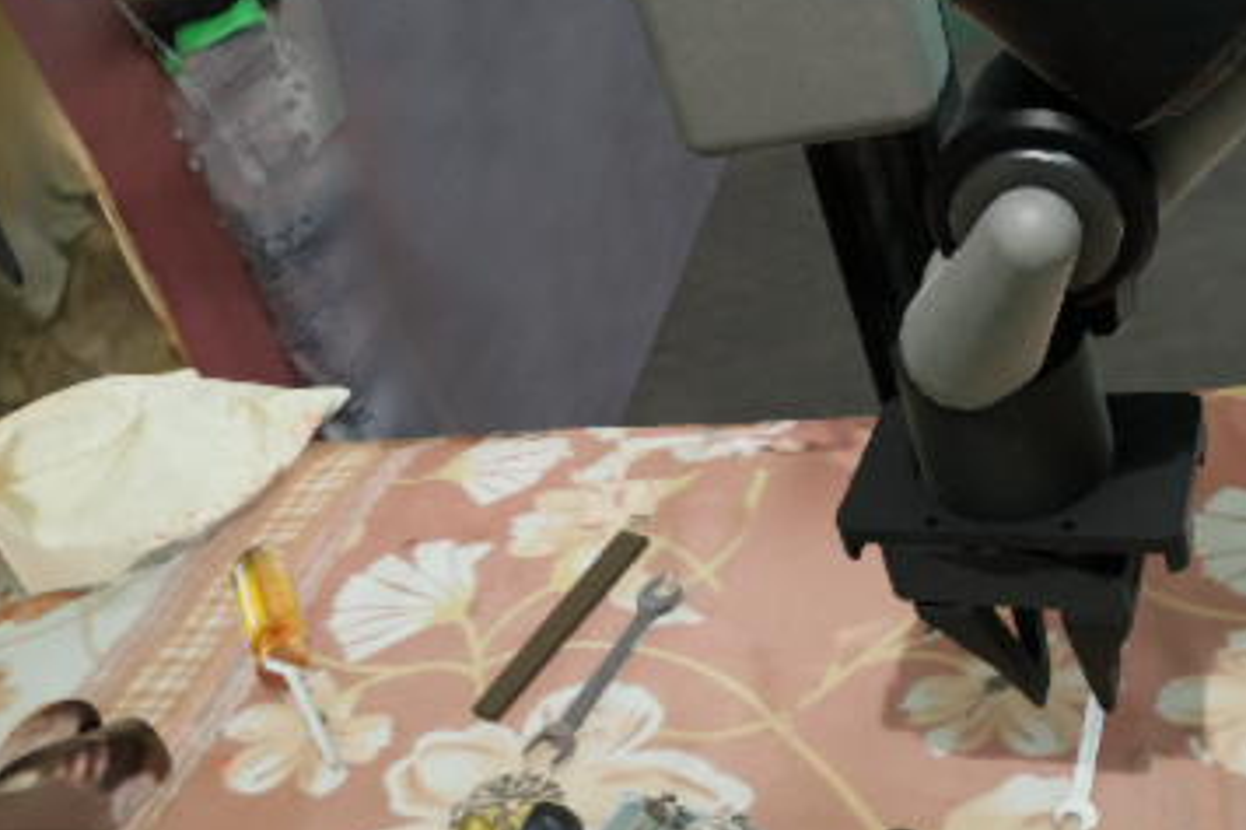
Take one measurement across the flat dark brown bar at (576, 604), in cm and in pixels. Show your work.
Real size ≈ 10.9 cm
Edges: (481, 717), (636, 535)
Apparent size = √((636 - 481)² + (717 - 535)²) = 239 px
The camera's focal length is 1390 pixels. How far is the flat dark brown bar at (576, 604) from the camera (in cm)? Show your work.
Distance = focal length · real size / apparent size = 1390 · 10.9 / 239 = 63.4 cm
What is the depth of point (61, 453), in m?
0.725
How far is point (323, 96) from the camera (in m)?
1.541
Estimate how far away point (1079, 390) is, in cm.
38.5
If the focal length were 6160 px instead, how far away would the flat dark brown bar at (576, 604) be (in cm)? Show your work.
Distance = focal length · real size / apparent size = 6160 · 10.9 / 239 = 280.9 cm
